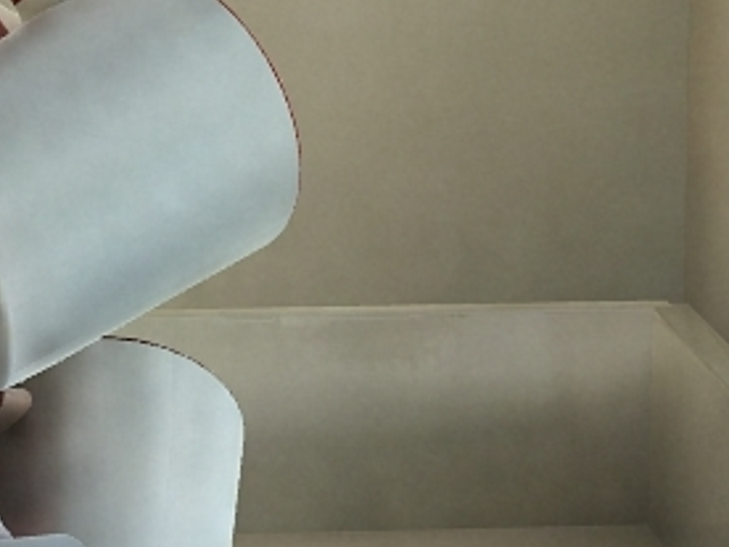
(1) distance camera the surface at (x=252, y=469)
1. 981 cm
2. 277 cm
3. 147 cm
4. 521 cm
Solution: 3
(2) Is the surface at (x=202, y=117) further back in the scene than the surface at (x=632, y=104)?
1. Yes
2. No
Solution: 2
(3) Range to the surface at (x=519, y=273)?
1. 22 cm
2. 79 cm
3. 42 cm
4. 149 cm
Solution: 4
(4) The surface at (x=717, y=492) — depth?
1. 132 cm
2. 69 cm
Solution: 1
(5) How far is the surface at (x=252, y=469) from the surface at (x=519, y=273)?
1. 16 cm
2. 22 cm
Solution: 1
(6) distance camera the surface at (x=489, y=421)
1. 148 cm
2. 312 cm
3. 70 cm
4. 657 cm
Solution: 1
